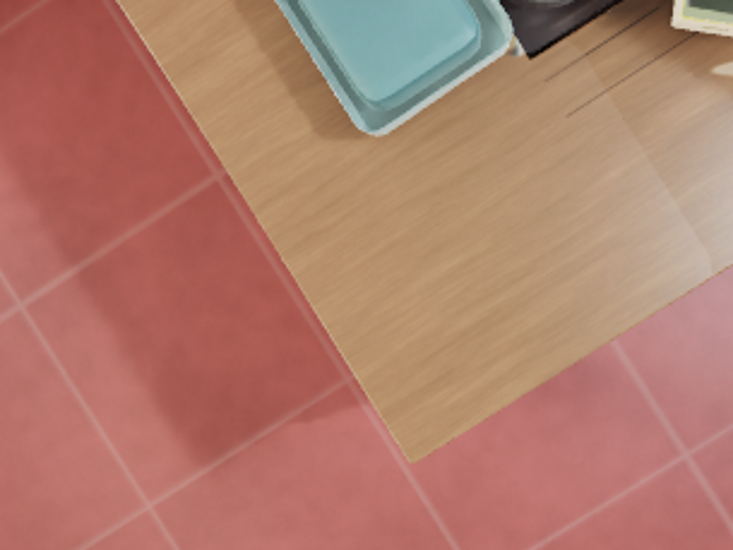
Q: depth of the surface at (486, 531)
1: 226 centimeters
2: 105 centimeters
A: 1
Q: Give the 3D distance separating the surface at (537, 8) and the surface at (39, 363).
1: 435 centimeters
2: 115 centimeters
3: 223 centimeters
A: 2
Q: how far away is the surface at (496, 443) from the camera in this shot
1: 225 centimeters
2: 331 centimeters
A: 1
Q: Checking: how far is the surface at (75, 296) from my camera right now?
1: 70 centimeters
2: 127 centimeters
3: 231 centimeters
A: 3
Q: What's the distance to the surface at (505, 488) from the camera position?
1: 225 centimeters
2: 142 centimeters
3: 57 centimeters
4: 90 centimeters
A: 1
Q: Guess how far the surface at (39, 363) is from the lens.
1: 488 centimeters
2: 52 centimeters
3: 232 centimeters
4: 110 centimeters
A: 3
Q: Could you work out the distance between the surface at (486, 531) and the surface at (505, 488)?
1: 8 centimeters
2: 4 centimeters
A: 1
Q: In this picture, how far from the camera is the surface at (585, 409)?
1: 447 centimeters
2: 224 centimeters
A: 2
